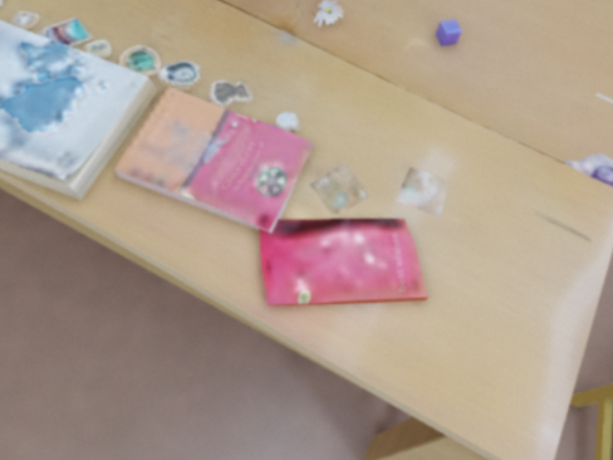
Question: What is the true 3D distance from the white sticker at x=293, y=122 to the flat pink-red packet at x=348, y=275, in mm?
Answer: 255

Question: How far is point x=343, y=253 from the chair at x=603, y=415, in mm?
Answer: 928

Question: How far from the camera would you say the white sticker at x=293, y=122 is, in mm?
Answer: 818

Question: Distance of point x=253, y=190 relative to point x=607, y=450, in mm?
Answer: 1044

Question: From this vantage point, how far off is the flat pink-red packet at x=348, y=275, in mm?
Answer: 708

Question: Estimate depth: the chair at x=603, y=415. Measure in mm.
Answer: 1272

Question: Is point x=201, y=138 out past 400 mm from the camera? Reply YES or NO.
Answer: YES

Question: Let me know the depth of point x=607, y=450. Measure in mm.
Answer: 1234

